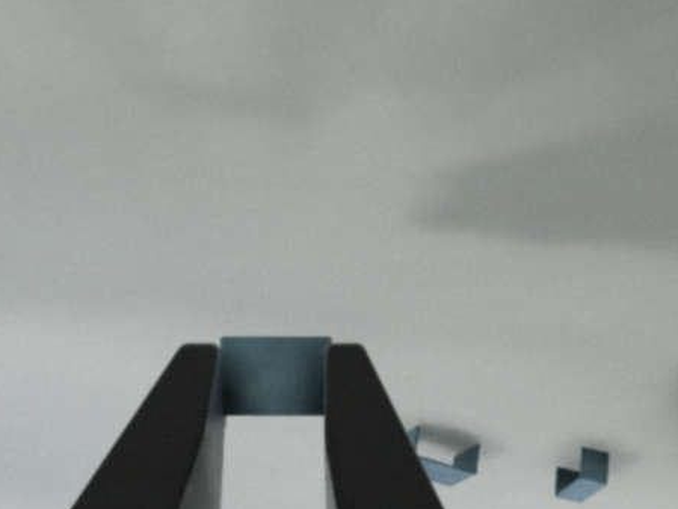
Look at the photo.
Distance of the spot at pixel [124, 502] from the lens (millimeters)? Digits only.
93
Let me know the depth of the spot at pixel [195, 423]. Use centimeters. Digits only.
10.1
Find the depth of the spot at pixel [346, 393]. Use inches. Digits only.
4.1
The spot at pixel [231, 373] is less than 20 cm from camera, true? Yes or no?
Yes.
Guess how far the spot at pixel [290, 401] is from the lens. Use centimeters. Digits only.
11.6
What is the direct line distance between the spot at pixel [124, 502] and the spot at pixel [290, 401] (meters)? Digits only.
0.028
